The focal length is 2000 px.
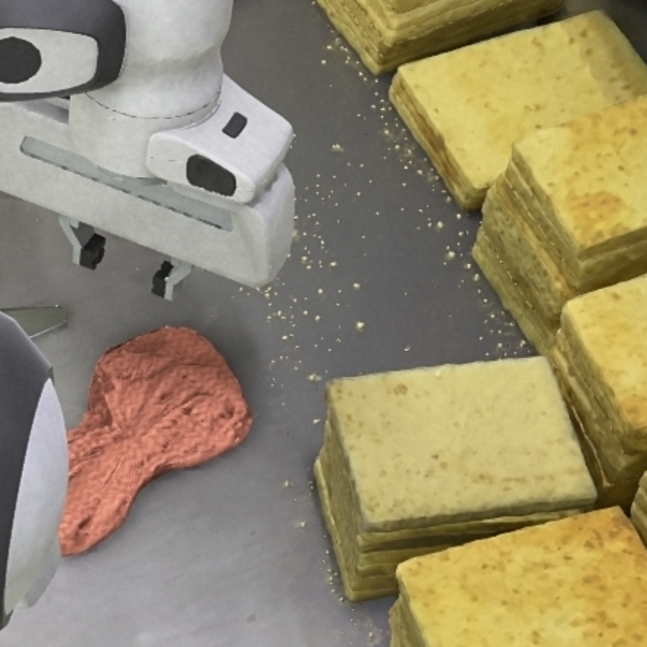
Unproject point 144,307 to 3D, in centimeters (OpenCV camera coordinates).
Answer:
(-12.6, -1.1, 140.8)

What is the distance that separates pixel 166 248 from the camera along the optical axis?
1.241 m

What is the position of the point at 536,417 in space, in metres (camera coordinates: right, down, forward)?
(0.134, 0.059, 1.257)

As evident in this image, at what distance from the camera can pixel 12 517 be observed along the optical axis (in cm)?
52.2

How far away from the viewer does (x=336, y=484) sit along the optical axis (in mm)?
1280

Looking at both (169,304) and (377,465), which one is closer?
(377,465)

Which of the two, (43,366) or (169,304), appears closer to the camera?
(43,366)

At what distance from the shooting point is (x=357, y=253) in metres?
1.454

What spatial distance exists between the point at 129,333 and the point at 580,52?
0.417 metres

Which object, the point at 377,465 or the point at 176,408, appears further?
the point at 176,408

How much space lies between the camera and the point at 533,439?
124.6cm

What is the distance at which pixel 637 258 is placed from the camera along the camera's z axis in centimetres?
134.7

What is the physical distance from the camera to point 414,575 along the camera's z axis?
115.1 centimetres

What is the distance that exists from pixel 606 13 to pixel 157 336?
45.6 cm

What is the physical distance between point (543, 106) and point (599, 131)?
13.6 centimetres

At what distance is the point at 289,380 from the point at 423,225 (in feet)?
0.575

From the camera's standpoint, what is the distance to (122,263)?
1.430 meters

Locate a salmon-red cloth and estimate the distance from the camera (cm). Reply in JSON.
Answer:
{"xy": [134, 432], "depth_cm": 132.8}
